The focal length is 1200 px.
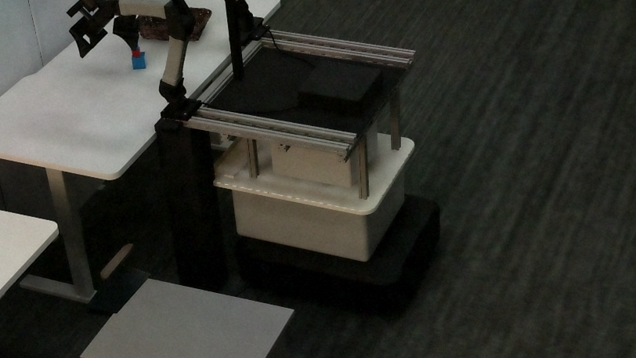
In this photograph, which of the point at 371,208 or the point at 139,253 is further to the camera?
the point at 139,253

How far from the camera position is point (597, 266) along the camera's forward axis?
15.336 feet

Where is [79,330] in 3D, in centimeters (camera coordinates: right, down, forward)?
(-90.6, 57.7, 454.2)

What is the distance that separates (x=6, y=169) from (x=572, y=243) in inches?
88.99

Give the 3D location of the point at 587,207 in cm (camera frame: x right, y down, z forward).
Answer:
(112.5, 12.1, 499.4)

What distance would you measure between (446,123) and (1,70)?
2.101 metres

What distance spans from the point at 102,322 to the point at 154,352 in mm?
909

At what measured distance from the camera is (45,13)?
4.723 m

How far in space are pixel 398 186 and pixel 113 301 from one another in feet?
4.137

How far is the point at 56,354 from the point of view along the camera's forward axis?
4.440m

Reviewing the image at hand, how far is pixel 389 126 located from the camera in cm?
561.0

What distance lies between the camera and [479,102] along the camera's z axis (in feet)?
18.839

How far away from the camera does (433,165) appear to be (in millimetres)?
5320

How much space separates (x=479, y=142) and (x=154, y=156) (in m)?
1.491

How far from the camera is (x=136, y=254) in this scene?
4911mm

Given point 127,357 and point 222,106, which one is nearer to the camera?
point 127,357

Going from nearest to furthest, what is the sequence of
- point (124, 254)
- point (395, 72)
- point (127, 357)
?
point (127, 357), point (124, 254), point (395, 72)

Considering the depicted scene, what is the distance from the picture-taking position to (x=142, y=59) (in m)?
4.630

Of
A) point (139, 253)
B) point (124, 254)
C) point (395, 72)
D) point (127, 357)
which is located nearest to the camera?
point (127, 357)

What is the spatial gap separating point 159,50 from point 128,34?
0.255 m

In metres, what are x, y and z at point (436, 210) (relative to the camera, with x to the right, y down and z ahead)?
(0.468, 0.124, 4.722)

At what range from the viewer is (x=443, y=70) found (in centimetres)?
601.1

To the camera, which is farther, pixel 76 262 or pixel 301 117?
pixel 76 262
